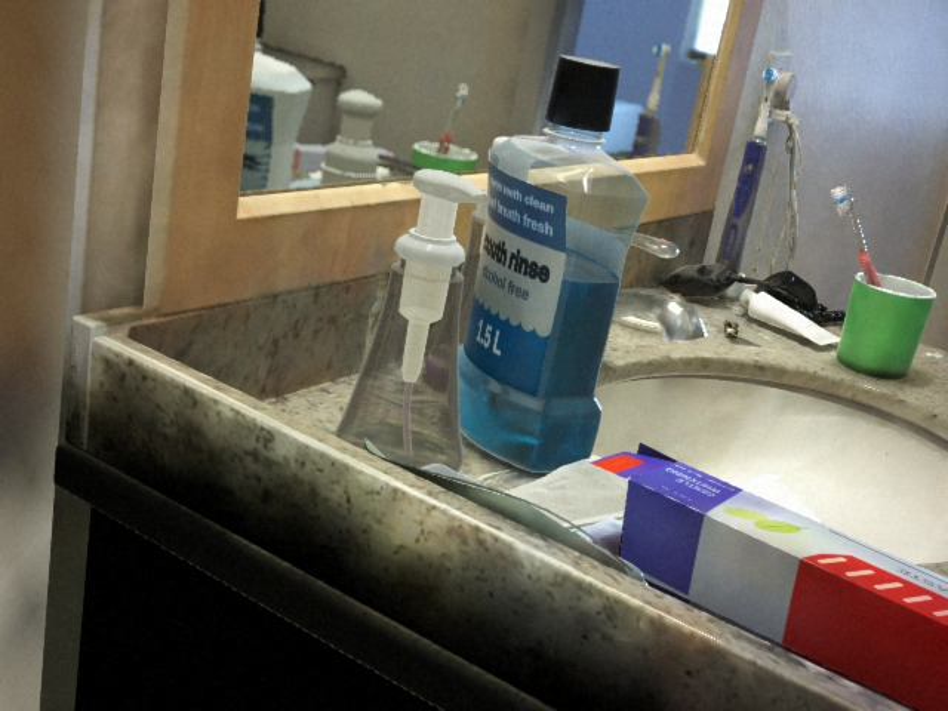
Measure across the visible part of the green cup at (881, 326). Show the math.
Physical span ≈ 7.0 cm
Edge pixels: (845, 317), (920, 336)
Span in pixels = √((920 − 845)² + (336 − 317)²) = 77 px
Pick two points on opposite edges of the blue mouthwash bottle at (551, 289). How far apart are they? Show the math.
Physical span ≈ 22.4 cm
Edge pixels: (525, 469), (576, 128)
Span in pixels = √((576 − 525)² + (469 − 128)²) = 345 px
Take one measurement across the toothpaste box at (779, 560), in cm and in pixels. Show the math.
Physical span ≈ 6.2 cm
Edge pixels: (749, 629), (800, 514)
Span in pixels = √((800 − 749)² + (629 − 514)²) = 126 px
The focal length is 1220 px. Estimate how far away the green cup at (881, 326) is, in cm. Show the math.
Distance from the camera = focal length × physical span ÷ span in pixels = 1220 × 7.0 ÷ 77 = 110.9 cm
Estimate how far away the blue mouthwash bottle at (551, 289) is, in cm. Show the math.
Distance from the camera = focal length × physical span ÷ span in pixels = 1220 × 22.4 ÷ 345 = 79.2 cm
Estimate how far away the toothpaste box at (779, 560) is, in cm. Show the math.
Distance from the camera = focal length × physical span ÷ span in pixels = 1220 × 6.2 ÷ 126 = 60.0 cm
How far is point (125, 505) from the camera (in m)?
0.70
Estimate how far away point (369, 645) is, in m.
0.61
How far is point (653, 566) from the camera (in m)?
0.59
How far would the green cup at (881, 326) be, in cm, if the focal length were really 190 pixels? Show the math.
Distance from the camera = focal length × physical span ÷ span in pixels = 190 × 7.0 ÷ 77 = 17.3 cm
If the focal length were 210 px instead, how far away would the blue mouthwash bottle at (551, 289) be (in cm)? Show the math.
Distance from the camera = focal length × physical span ÷ span in pixels = 210 × 22.4 ÷ 345 = 13.6 cm
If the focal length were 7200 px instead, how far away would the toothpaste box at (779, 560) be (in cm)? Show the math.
Distance from the camera = focal length × physical span ÷ span in pixels = 7200 × 6.2 ÷ 126 = 354.3 cm
